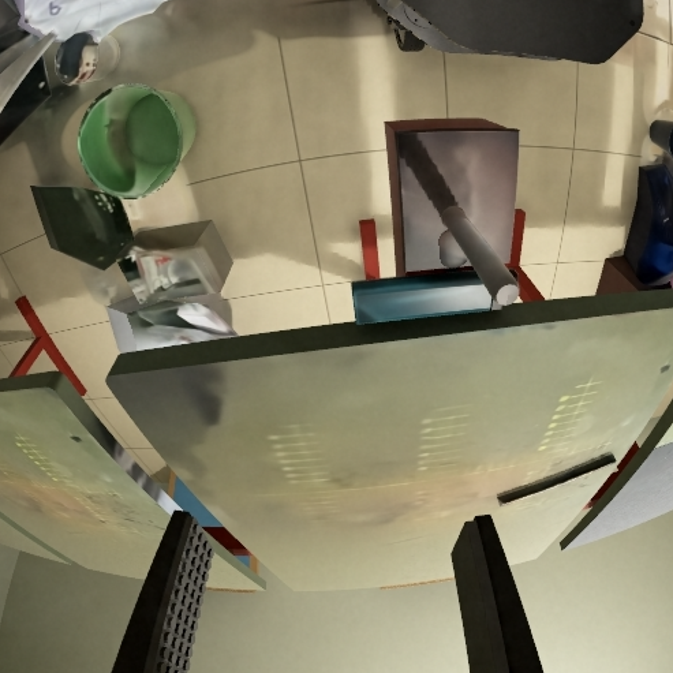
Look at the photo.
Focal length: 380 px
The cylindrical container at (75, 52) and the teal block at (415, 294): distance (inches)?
40.7
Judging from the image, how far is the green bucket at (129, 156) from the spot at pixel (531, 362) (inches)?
42.3
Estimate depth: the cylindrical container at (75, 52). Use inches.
22.7
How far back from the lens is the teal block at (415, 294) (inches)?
6.9
